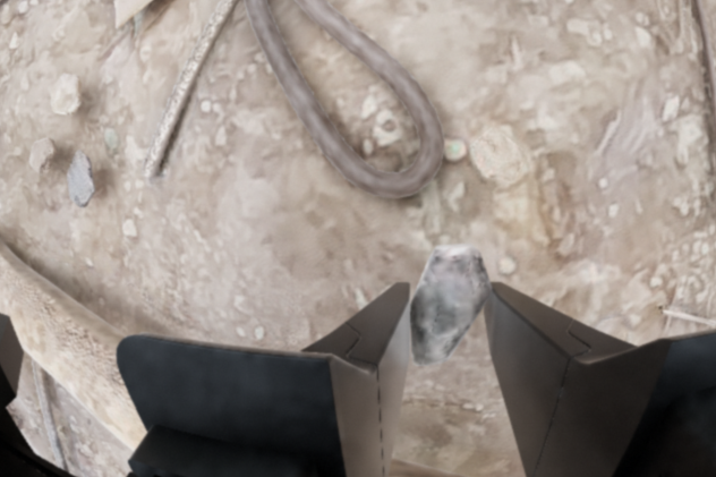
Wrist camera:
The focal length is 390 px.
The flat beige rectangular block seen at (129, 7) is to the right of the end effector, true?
No.
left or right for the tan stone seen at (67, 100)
Left.
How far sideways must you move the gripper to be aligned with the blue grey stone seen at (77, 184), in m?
0.20 m to the left.
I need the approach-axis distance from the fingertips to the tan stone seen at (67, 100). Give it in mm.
69 mm.
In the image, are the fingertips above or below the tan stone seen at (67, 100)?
Below.
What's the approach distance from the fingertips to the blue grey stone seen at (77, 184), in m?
0.06 m.
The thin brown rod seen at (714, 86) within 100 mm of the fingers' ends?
No.
